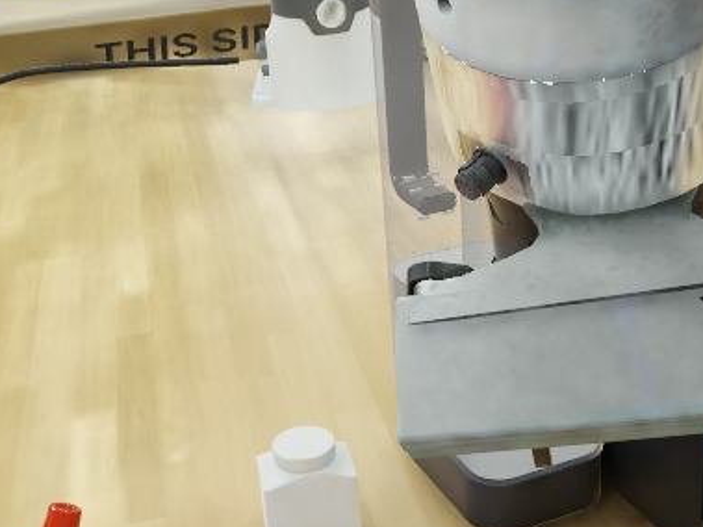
### Check the photo: how much farther is the spot at pixel x=299, y=162 than the white small bottle seen at x=303, y=503 in inches? Tell me briefly.
Just about 24.8 in.

### From the camera, how far is the spot at pixel x=410, y=303 in inches? Tell me briefly.
Approximately 11.3 in.

### Please identify which of the spot at pixel x=685, y=25 and the spot at pixel x=279, y=218 is nearest the camera. Tell me briefly.
Going with the spot at pixel x=685, y=25.

### Can you tell how far the spot at pixel x=143, y=199 is from the camera in inches? Answer in a sentence.
I'd say 44.1 in.

### Is it more than 110 in from the camera to the spot at pixel x=175, y=132?
No

### The spot at pixel x=605, y=448 is how far from the camera in inches? Tell me briefly.
Around 24.3 in.

### If I drew a straight line from the spot at pixel x=685, y=25 to the spot at pixel x=299, y=162, how long would it be in inches? Tell me briefly.
Looks like 37.1 in.

